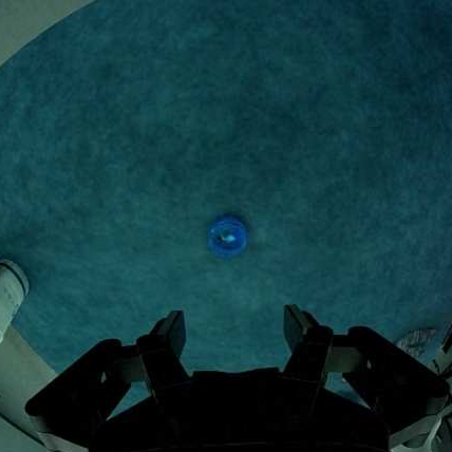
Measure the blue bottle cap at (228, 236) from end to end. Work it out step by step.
True span ≈ 3.3 cm
Opposite edges: (228, 217), (228, 256)
Span in the image = 256 - 217 = 39 px
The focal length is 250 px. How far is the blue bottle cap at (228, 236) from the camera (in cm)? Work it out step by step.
Distance from the camera = focal length * true span / span in the image = 250 * 3.3 / 39 = 21.2 cm
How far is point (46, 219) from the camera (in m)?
0.198
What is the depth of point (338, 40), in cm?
12.7
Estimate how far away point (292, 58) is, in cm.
13.8
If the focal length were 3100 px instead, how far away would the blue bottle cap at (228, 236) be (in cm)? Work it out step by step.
Distance from the camera = focal length * true span / span in the image = 3100 * 3.3 / 39 = 262.3 cm
